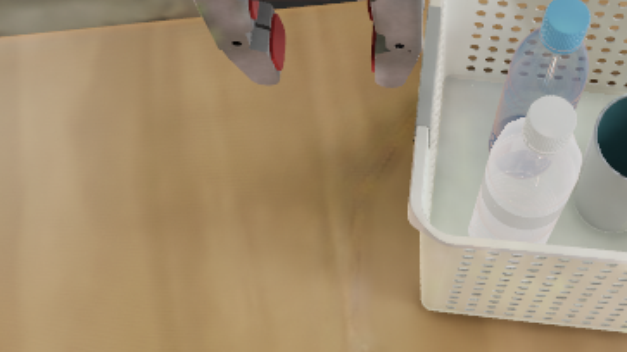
[INFO] depth to the tumbler near (608,182): 80 centimeters.
[INFO] estimated depth of the white plastic basket near (462,102): 94 centimeters.
[INFO] viewer distance to the translucent bottle near (529,206): 74 centimeters.
[INFO] distance between the translucent bottle near (529,206) and the white plastic basket near (462,102): 22 centimeters.
[INFO] d(point (584,102), point (246,188)): 31 centimeters.
